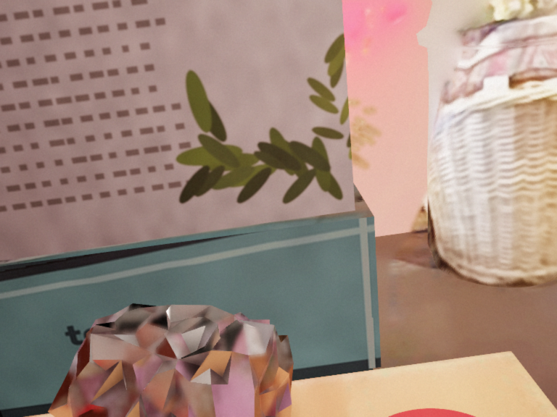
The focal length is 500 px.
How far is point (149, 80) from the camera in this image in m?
0.343

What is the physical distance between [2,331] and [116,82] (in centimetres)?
21.4

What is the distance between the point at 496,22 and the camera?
894 mm

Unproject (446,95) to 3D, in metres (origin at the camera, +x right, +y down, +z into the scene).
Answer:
(0.346, -0.232, 1.030)

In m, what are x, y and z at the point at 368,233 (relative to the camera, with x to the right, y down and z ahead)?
(0.068, 0.019, 0.377)

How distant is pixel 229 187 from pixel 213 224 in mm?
31

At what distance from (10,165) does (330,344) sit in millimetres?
278

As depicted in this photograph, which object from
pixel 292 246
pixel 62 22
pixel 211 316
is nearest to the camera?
pixel 211 316

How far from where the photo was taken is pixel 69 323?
388 millimetres

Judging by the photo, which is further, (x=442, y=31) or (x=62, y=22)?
(x=442, y=31)

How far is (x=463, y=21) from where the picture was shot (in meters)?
0.938

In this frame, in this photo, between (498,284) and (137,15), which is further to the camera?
(498,284)

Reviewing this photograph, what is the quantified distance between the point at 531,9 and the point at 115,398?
94.5 cm

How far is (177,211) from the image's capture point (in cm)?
37.6

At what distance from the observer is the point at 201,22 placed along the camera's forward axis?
0.334 m

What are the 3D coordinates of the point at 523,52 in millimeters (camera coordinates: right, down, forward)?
(438, -280, 895)

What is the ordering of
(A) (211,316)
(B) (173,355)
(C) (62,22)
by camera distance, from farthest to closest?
1. (C) (62,22)
2. (A) (211,316)
3. (B) (173,355)

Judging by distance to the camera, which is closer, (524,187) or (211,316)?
(211,316)

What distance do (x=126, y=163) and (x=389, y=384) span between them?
0.231 metres

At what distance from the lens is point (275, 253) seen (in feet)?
1.242

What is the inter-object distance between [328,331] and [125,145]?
0.213 meters

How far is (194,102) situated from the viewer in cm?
35.0

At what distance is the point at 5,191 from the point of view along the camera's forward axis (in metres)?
0.359
